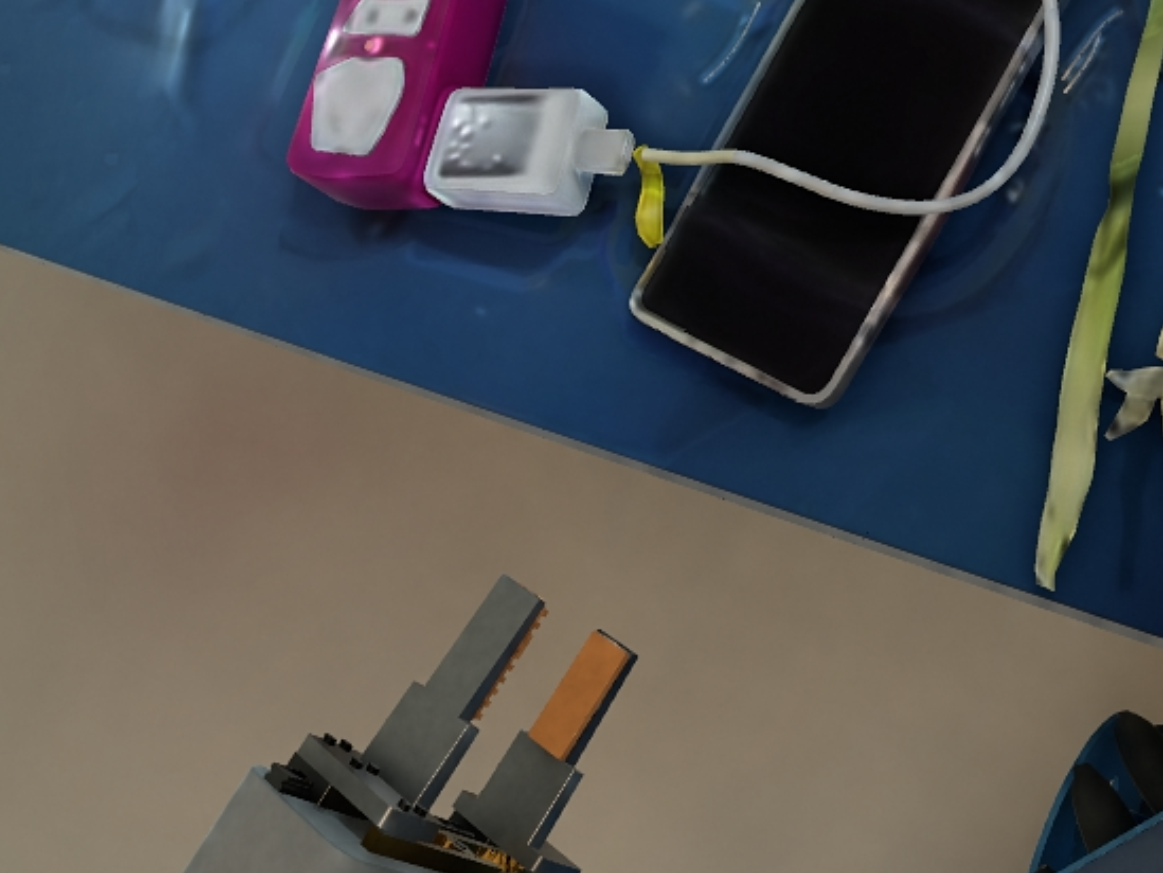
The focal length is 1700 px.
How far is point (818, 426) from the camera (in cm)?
49.7
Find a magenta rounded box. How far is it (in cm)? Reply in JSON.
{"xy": [397, 28], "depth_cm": 60.3}
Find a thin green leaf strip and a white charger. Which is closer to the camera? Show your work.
Thin green leaf strip: at (1100, 299), depth ~ 45.9 cm
White charger: at (562, 134), depth ~ 55.3 cm
Comparison: 45.9 < 55.3
Answer: thin green leaf strip
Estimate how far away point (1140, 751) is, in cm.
92.7
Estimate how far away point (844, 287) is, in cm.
49.7
